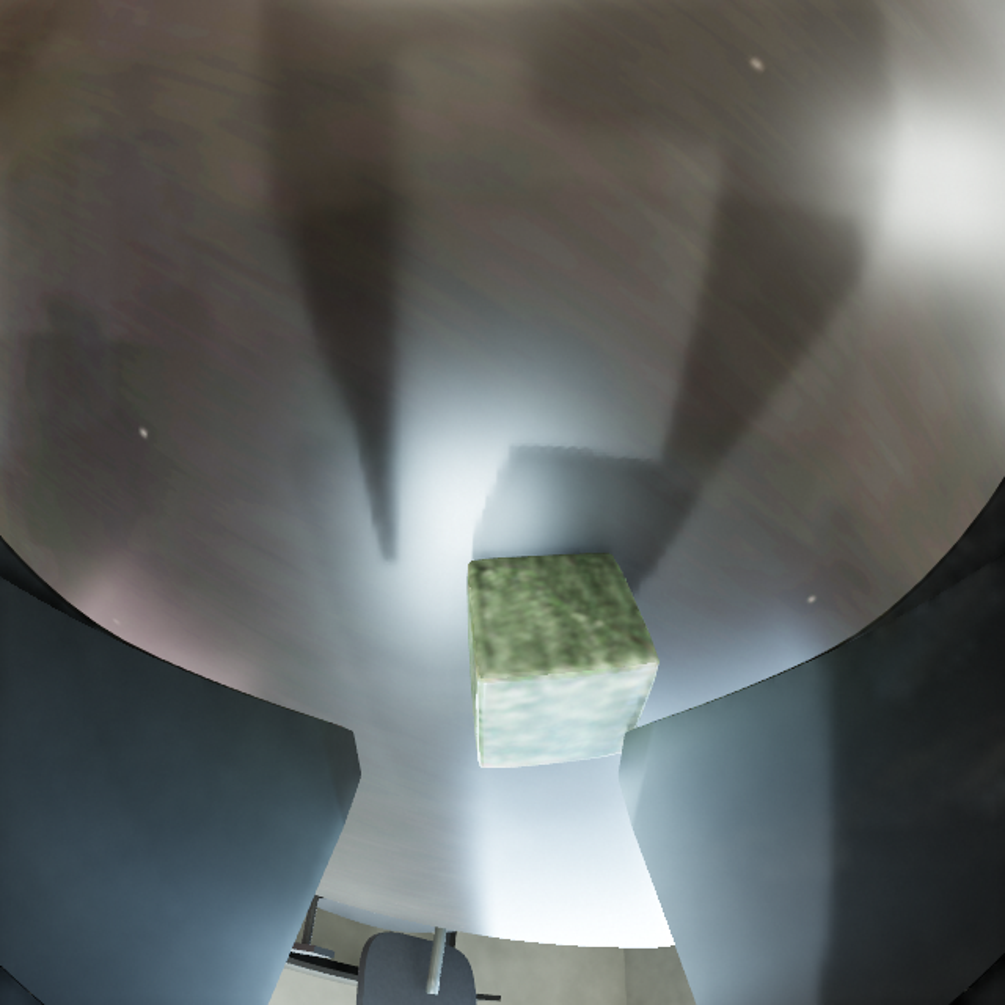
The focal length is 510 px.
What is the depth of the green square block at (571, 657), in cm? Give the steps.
True span ≈ 2.9 cm
Endpoints: (469, 664), (656, 653)
Span in the image = √((656 − 469)² + (664 − 653)²) = 187 px
Depth = focal length × true span / span in the image = 510 × 2.9 / 187 = 7.9 cm
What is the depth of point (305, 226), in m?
0.069
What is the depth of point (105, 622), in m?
0.125
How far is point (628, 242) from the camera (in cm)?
6.9
